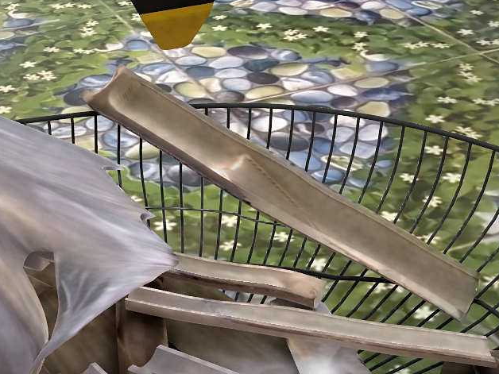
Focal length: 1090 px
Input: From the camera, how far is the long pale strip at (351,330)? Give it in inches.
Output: around 19.5 in
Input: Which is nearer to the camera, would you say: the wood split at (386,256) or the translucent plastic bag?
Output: the translucent plastic bag
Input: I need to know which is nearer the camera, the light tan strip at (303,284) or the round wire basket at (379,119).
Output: the light tan strip
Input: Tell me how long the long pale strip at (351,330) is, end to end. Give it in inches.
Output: around 6.5 in
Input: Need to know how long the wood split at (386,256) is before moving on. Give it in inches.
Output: around 9.1 in
